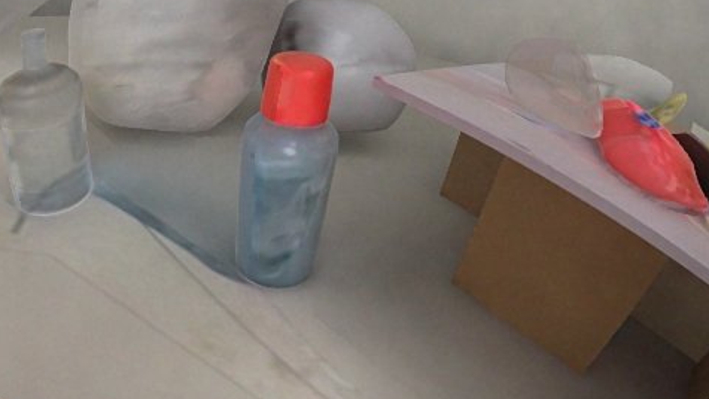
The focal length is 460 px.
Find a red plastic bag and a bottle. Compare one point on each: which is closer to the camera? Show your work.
Red plastic bag: at (642, 155), depth ≈ 50.3 cm
Bottle: at (273, 235), depth ≈ 74.4 cm
Comparison: 50.3 < 74.4
Closer to the camera: red plastic bag
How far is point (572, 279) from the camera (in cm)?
73.8
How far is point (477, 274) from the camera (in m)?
0.88
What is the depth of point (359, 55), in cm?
109.7
